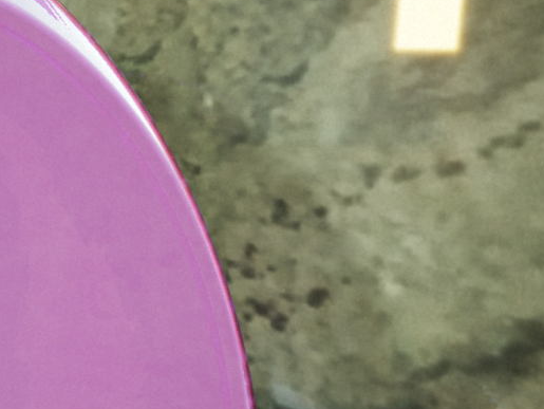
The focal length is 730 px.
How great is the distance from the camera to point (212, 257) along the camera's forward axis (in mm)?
94

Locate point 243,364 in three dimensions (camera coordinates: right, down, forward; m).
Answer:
(-0.004, 0.020, 0.092)

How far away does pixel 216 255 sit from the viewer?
3.70 inches

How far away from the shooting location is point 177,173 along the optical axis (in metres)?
0.10

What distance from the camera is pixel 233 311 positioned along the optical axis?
93 mm

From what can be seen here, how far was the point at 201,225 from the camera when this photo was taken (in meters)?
0.09

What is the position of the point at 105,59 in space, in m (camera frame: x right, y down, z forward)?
(-0.023, -0.020, 0.099)

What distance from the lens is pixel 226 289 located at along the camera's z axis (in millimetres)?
93

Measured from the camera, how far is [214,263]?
0.09 m

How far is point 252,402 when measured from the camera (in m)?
0.09

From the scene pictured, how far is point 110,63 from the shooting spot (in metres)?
0.10

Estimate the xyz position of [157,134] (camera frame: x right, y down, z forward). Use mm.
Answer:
(-15, -9, 97)
